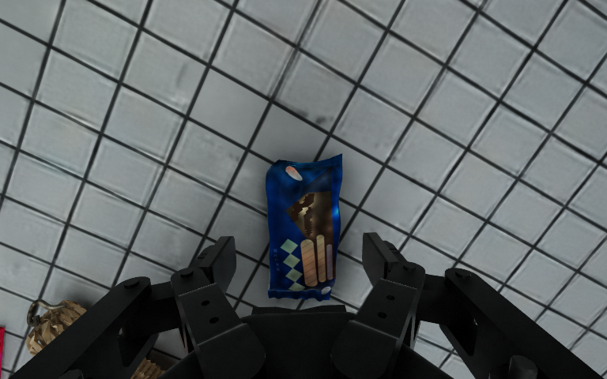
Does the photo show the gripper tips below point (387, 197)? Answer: Yep
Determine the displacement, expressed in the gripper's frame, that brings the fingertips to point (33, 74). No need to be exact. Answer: Left by 7 in, up by 4 in, forward by 2 in
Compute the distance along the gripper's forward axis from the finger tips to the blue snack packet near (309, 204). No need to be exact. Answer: 1 in
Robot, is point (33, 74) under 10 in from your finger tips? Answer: Yep
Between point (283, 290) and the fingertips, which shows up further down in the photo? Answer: Point (283, 290)
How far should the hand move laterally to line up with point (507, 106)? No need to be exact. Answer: Right by 6 in
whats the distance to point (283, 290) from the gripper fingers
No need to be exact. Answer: 2 in
